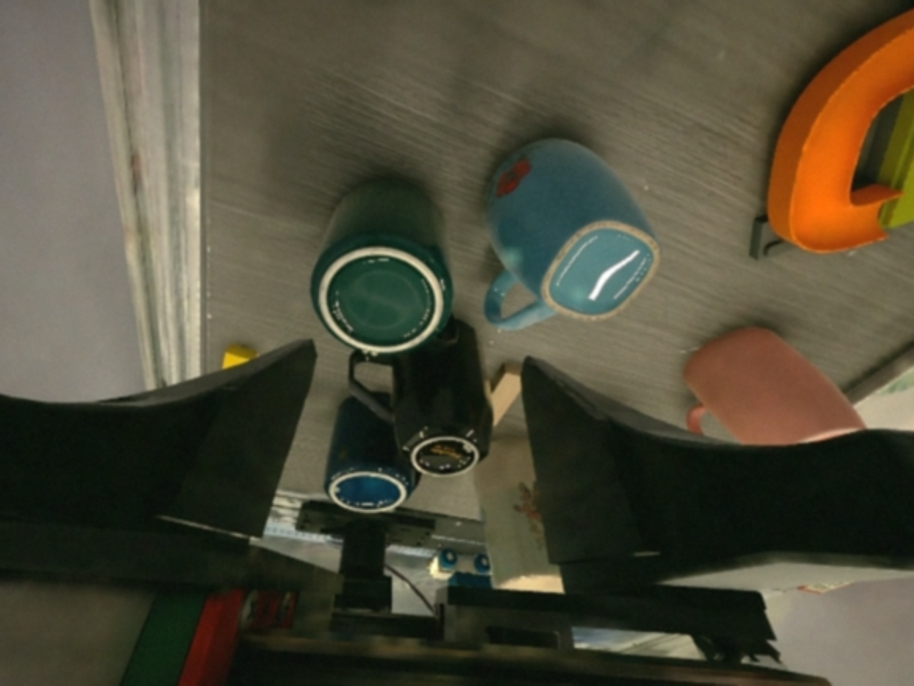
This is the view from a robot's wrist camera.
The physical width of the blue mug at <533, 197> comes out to 0.094 meters.
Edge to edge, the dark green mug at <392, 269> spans 0.078 meters.
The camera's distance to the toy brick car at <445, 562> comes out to 0.572 meters.
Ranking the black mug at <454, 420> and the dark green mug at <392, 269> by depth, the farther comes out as the black mug.
